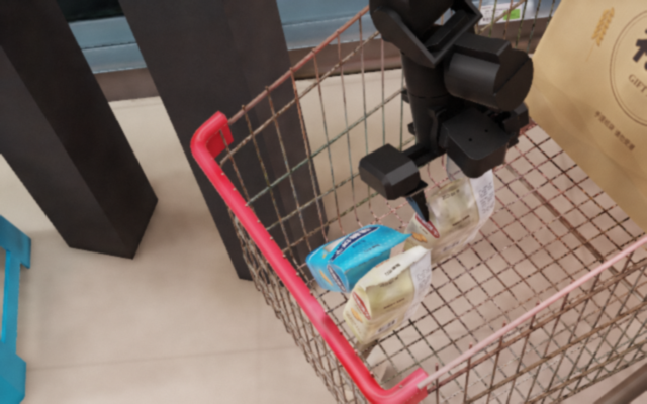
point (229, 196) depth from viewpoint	86.7 cm
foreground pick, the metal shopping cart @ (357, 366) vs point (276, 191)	the metal shopping cart @ (357, 366)
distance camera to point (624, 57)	104.8 cm
